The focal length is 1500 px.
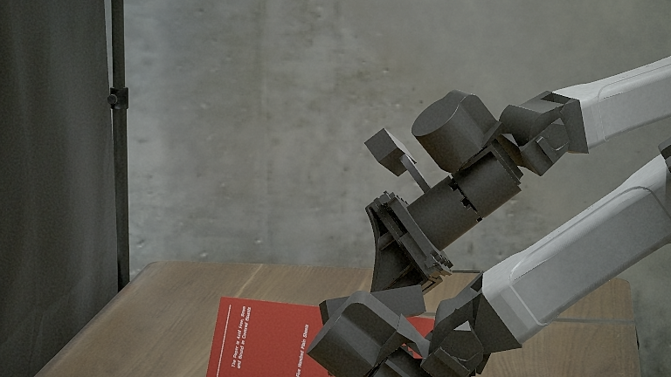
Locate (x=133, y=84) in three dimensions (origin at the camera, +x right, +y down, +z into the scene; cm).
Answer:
(-31.4, -16.2, 233.5)

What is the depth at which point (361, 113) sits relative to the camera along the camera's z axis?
7.501ft

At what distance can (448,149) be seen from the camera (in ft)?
4.812

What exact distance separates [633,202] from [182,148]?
1.249 metres

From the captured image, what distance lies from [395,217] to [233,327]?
0.204m

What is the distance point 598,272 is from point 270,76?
1.156m

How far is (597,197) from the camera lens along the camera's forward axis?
2254 millimetres

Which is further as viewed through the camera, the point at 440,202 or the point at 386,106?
the point at 386,106

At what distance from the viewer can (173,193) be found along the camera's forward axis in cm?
236.1

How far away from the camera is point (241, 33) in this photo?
7.516ft

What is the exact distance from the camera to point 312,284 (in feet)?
7.323

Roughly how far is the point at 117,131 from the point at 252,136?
0.209 meters

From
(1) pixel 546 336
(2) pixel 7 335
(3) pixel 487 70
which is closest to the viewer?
(2) pixel 7 335

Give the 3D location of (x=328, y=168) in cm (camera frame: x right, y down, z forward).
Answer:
(-1.1, -3.0, 231.3)

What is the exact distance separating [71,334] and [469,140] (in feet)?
2.641

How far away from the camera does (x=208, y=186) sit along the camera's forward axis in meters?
2.350

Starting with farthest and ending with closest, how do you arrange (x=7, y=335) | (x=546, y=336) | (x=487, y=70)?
(x=487, y=70) > (x=546, y=336) > (x=7, y=335)

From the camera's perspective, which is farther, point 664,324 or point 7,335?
point 664,324

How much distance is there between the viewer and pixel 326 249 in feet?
7.676

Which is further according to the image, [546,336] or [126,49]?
[126,49]

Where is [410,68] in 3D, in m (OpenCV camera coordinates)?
(0.112, -0.181, 2.260)

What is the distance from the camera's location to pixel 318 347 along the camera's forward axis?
1.248 m

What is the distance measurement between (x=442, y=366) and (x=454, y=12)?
1090mm
